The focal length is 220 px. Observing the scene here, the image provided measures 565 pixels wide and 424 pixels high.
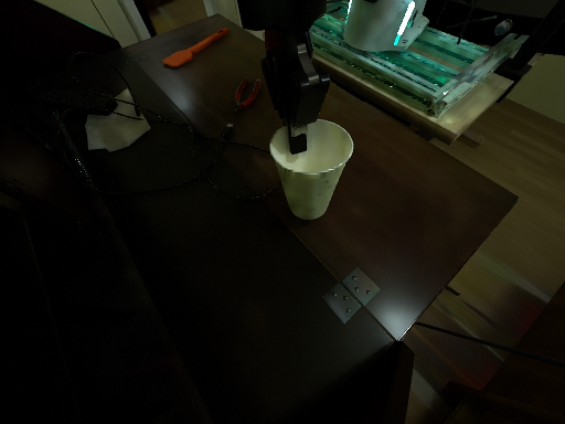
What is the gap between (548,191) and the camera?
1.274m

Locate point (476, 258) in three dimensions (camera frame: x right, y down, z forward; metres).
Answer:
(0.959, 0.232, 1.114)

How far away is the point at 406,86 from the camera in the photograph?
491 mm

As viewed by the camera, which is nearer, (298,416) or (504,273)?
(298,416)

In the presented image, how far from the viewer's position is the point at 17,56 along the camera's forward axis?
0.550 meters

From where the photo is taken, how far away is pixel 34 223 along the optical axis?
24.7 cm

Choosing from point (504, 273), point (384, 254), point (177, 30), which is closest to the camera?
point (384, 254)

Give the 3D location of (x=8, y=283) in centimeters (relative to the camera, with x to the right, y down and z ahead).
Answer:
(-24.1, 6.3, 19.8)

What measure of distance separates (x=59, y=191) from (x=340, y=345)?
45.9 cm

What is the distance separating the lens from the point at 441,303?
102.6 centimetres

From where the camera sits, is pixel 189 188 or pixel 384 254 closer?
pixel 384 254

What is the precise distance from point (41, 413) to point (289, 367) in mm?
217

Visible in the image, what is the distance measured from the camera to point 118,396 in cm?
26.2

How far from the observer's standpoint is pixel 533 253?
111.4 centimetres

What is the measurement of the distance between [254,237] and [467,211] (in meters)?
0.350

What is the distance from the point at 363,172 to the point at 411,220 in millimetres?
115

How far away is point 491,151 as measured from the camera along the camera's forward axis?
1.429m
